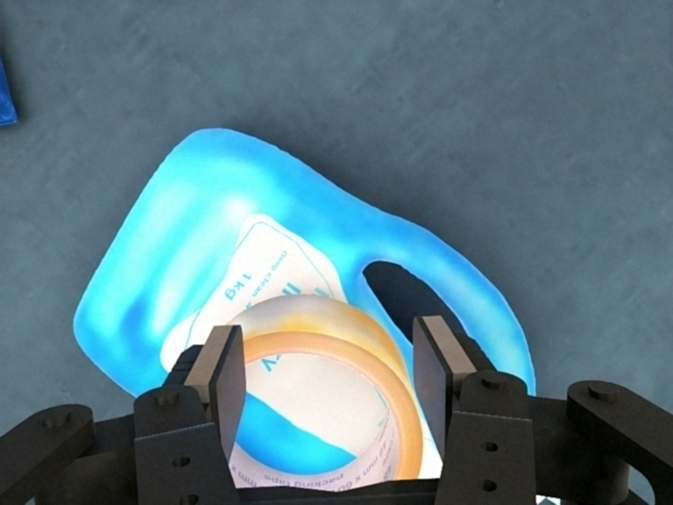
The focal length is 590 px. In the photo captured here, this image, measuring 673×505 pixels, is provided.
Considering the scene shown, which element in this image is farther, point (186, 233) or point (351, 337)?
point (186, 233)

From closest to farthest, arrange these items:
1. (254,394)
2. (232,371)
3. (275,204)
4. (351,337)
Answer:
(232,371), (351,337), (275,204), (254,394)

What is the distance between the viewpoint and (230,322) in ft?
0.810

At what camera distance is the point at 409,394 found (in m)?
0.219

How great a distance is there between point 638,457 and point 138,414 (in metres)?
0.084

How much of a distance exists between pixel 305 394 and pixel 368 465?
0.136 feet

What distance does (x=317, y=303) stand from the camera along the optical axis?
0.238 meters

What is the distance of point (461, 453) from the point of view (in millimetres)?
82

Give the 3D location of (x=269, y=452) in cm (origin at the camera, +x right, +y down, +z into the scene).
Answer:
(-3.1, 9.2, 26.9)

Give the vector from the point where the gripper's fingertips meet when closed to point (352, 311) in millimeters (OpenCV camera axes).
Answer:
(9, -4, 90)

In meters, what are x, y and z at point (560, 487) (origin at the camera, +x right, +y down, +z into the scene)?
(0.041, 0.043, 0.107)

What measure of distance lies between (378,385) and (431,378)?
86mm

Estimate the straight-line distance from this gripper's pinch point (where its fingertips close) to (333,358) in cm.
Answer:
6.2

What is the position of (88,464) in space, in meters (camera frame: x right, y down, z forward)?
(-0.043, 0.037, 0.102)

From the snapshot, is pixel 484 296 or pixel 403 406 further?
pixel 484 296

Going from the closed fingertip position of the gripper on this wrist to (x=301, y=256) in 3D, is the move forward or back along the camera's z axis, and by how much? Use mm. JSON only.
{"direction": "forward", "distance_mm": 92}

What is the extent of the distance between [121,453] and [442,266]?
192mm

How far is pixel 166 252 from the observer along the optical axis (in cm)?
24.3

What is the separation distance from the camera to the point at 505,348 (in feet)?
0.917

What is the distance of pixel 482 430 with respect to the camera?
0.087 metres

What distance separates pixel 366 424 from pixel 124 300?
12.0 centimetres

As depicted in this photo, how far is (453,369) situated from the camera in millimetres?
121

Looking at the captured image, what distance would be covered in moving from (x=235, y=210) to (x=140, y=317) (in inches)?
2.48

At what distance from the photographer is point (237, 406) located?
14.4 centimetres

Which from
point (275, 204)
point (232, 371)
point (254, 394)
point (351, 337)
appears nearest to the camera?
point (232, 371)

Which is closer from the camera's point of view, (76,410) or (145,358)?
(76,410)

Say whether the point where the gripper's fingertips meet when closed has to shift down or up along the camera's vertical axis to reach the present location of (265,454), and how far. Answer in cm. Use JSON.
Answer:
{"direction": "down", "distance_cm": 6.5}
